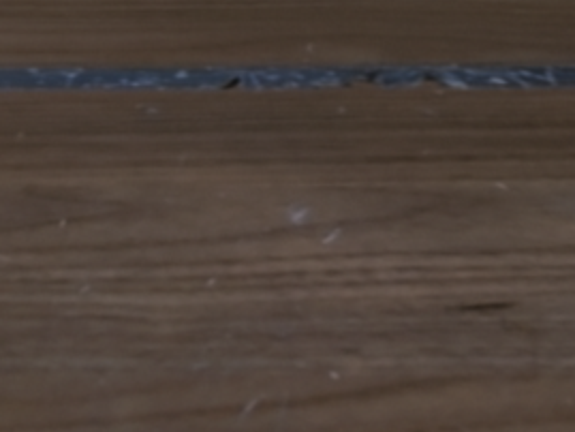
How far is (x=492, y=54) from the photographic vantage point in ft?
1.054

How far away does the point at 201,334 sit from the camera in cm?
16.7

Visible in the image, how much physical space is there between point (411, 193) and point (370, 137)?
0.035 meters

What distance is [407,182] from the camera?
0.767ft

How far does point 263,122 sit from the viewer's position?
10.13 inches

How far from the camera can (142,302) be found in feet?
0.571

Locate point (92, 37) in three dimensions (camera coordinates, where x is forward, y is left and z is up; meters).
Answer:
(0.305, 0.090, 0.080)

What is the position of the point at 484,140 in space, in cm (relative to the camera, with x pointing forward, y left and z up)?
(26.1, -6.9, 2.5)

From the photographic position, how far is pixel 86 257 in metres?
0.186

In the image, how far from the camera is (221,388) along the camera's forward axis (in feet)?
0.505

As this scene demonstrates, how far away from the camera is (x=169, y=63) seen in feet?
0.954

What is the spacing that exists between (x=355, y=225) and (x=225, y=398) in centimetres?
8.0

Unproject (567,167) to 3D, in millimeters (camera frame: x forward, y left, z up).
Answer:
(250, -94, 14)

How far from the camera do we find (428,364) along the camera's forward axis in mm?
168
